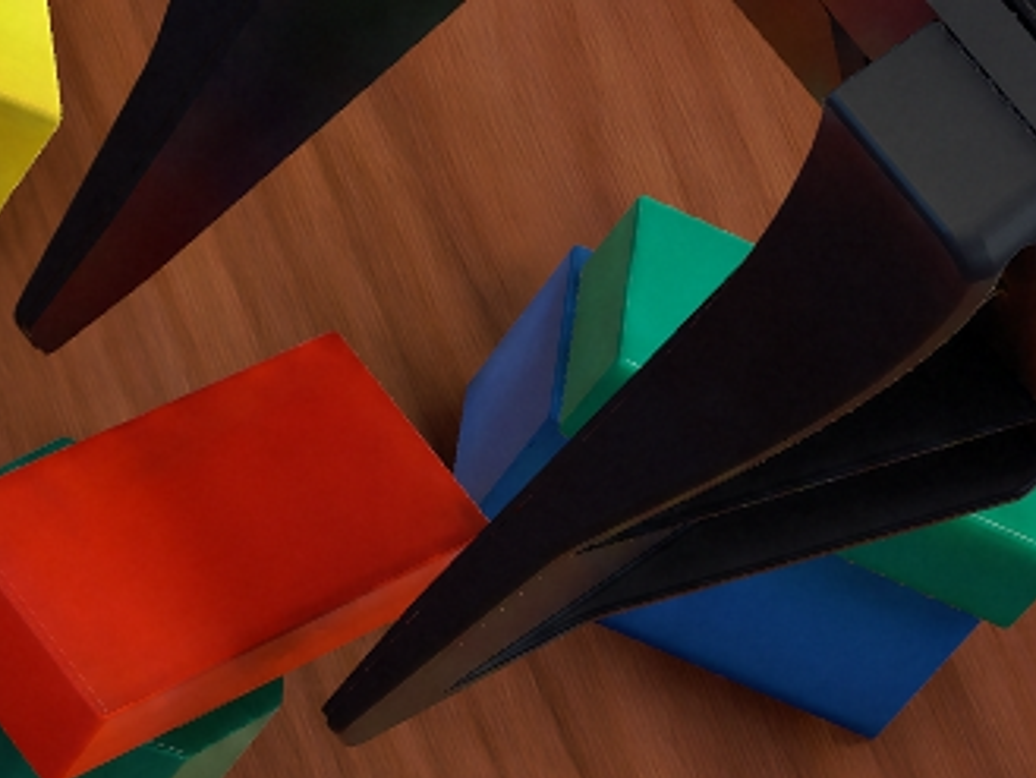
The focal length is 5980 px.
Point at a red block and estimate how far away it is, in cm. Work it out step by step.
Location: (102, 631)
Endpoints: (126, 418), (257, 685)
Size in the image = sqrt((257 - 126)**2 + (685 - 418)**2) = 297 px
Actual size ~ 3.1 cm
Distance = focal length * actual size / size in the image = 5980 * 3.1 / 297 = 62.4 cm
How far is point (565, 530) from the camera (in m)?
0.576
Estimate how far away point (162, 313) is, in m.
0.713
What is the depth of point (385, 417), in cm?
64.0
